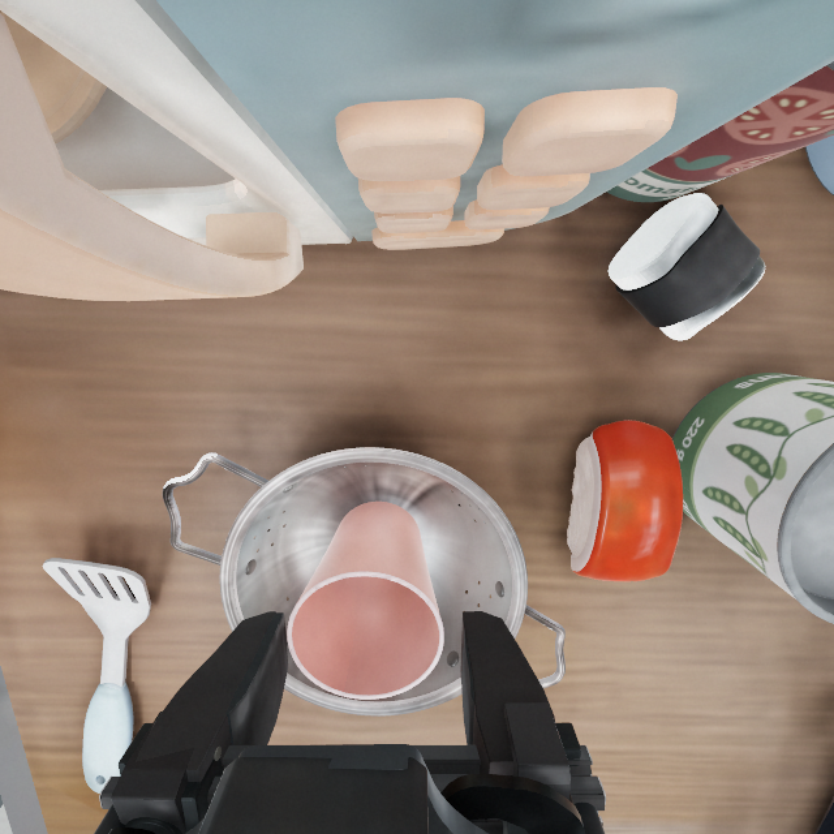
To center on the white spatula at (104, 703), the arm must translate left.
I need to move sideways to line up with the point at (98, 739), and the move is 125 mm to the left.
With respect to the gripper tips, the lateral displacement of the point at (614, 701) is 103 mm to the right.
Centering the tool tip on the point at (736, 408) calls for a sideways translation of 118 mm to the right.
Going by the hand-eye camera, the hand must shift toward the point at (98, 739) down.
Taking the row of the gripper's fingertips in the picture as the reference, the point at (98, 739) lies below it.
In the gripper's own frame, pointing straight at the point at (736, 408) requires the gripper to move up.
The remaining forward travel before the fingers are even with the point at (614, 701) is 45 mm.
